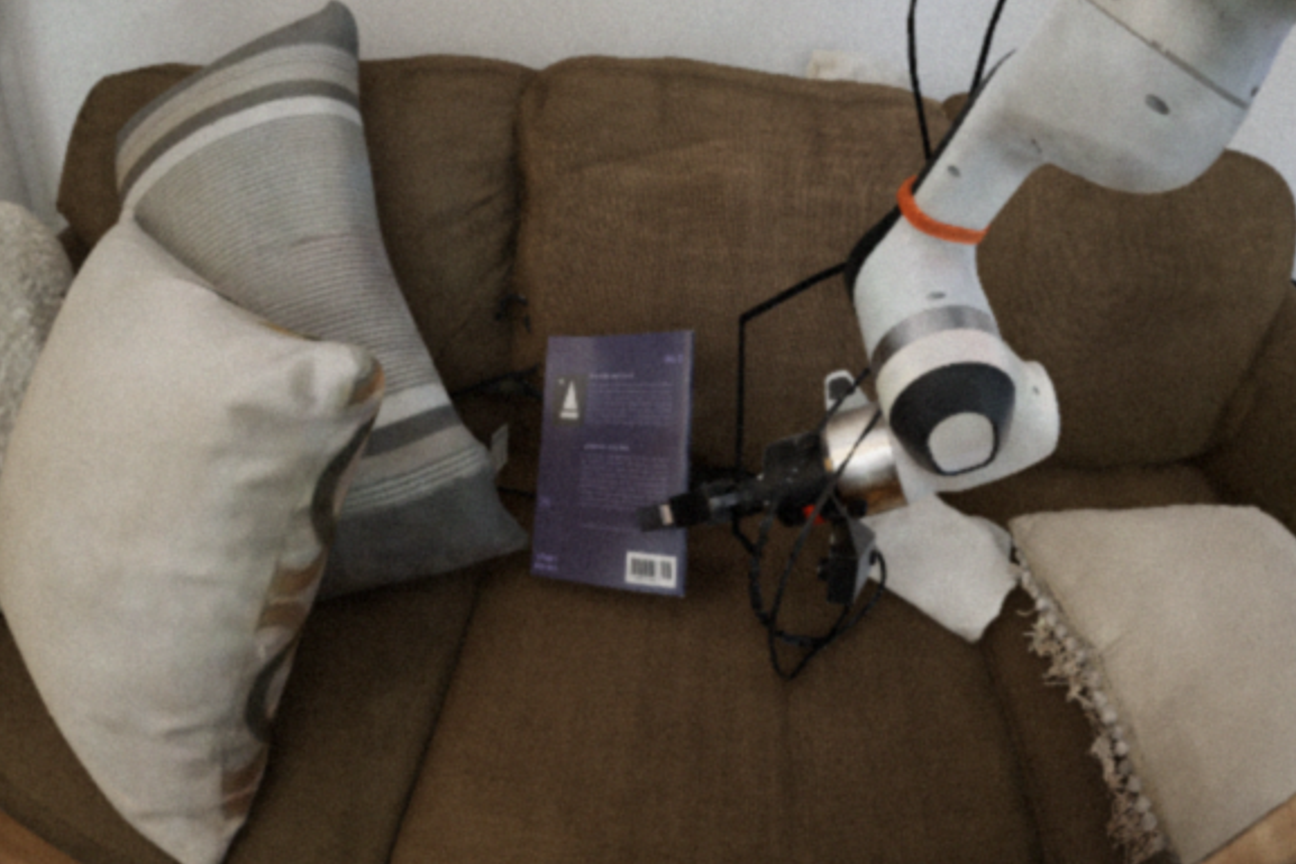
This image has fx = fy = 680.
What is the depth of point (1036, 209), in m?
0.684
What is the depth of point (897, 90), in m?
0.725
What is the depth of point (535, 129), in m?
0.725
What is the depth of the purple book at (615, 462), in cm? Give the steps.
True size: about 23.3 cm
Edge pixels: (607, 585), (625, 334)
Size in pixels = sqrt((625 - 607)^2 + (585 - 334)^2) = 252 px
Depth = focal length * true size / size in pixels = 680 * 23.3 / 252 = 62.9 cm
